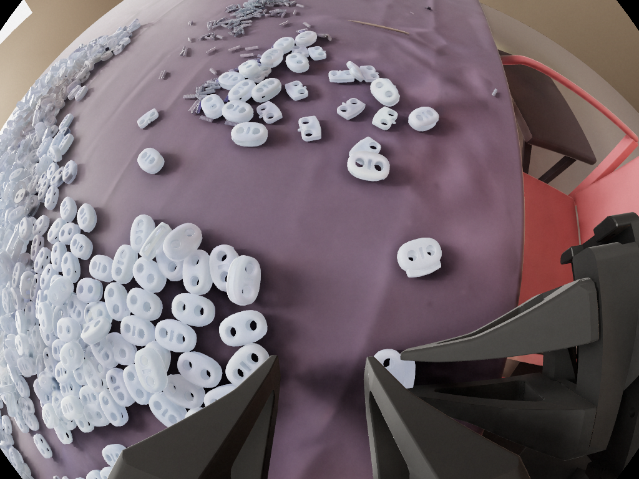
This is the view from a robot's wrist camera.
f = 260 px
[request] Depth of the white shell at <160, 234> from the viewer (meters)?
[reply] Approximately 0.126 m
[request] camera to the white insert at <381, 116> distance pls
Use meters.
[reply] Approximately 0.148 m
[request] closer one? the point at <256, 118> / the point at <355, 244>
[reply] The point at <355, 244>
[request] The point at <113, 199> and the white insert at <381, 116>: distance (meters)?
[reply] Approximately 0.185 m
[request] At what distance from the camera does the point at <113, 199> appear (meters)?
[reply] Approximately 0.139 m
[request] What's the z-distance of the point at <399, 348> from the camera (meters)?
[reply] Approximately 0.111 m
